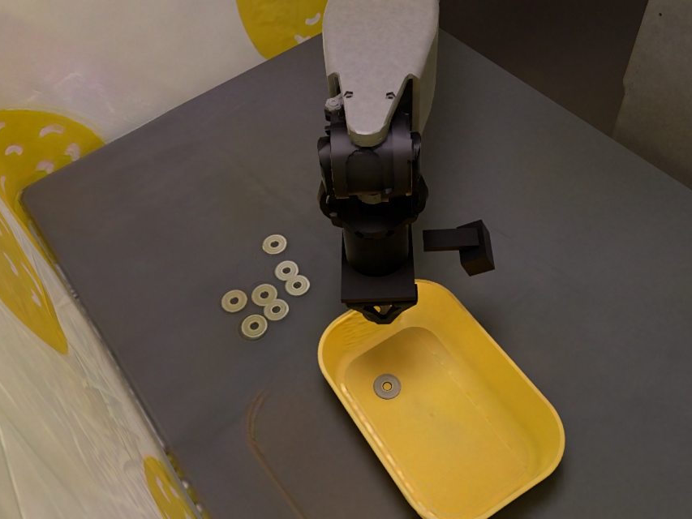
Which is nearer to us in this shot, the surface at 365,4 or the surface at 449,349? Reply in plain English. Going with the surface at 365,4.
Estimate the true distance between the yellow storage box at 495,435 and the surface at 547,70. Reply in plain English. roughly 1.756 m
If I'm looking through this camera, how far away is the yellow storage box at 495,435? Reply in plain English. 0.664 m from the camera.
